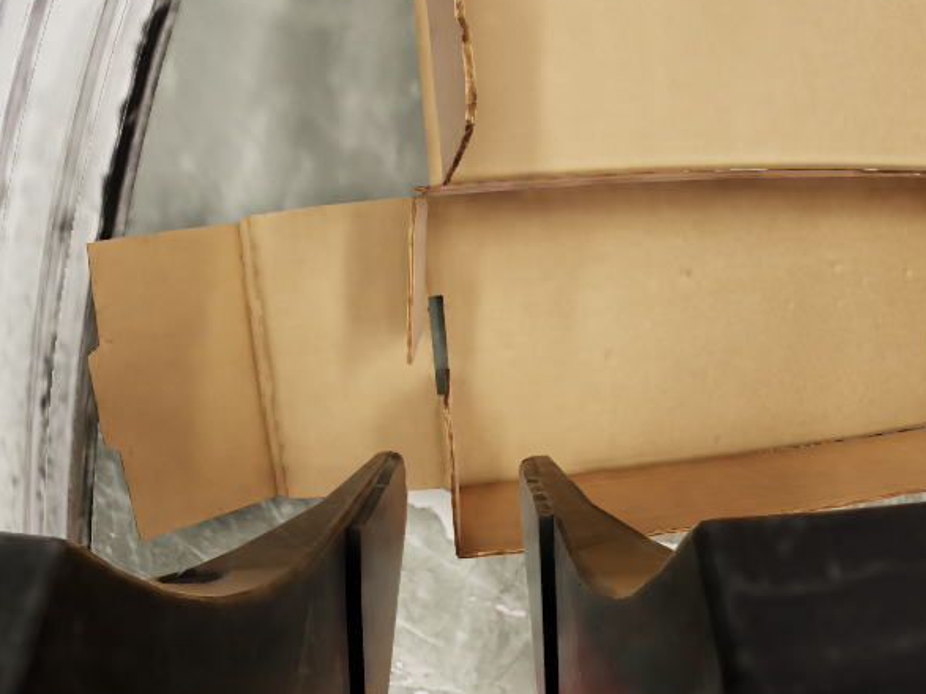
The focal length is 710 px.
Input: Point column 608, row 368 is how far from the camera?
Output: 21.3 cm.
Input: Looking at the gripper, is point column 608, row 368 off to its left or its right?
Output: Right.
Input: Sideways, where's point column 396, row 402 compared to the fingertips?
Output: 2.1 cm left.
Input: Robot, how far forward along the tool axis is point column 396, row 402 from your fingertips?
Output: 5.1 cm.
